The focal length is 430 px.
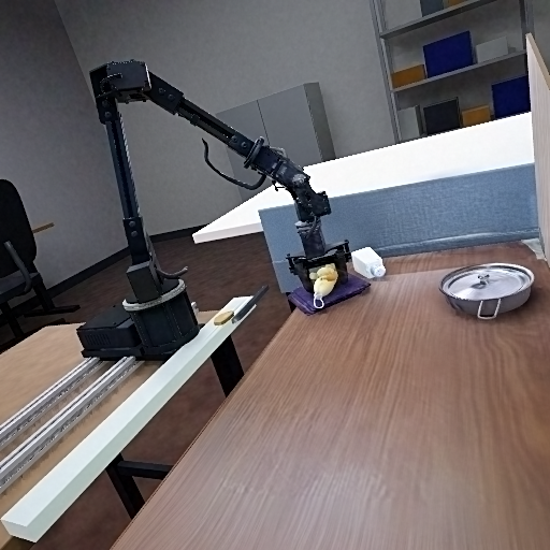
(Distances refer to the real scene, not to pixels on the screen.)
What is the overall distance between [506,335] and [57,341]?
81.0cm

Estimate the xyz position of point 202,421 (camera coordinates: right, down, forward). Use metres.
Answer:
(-0.276, 0.559, 1.649)

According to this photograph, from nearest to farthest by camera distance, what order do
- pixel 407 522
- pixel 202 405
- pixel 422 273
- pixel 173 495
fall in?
pixel 407 522 < pixel 173 495 < pixel 422 273 < pixel 202 405

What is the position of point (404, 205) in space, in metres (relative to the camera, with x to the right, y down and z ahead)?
(0.221, -0.119, 0.741)

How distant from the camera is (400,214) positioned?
74.9 cm

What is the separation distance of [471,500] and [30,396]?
634 millimetres

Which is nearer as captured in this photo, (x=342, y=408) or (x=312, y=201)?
(x=342, y=408)

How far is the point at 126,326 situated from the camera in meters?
0.642

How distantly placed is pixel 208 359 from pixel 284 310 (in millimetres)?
516

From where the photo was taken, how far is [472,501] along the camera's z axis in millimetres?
298

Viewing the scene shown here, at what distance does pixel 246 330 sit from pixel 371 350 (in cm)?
182.2

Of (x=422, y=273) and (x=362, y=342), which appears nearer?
(x=362, y=342)

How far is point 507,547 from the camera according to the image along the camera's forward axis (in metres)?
0.264

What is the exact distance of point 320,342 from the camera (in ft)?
1.844

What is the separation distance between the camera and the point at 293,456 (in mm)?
386

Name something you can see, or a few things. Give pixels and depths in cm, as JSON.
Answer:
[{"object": "silver pan", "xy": [468, 305], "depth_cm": 51.1}, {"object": "yellow duck", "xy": [328, 277], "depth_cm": 65.6}, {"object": "white container", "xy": [372, 262], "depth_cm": 69.9}]

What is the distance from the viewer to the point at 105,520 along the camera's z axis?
1.316 meters

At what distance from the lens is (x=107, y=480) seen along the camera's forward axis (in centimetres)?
148.4
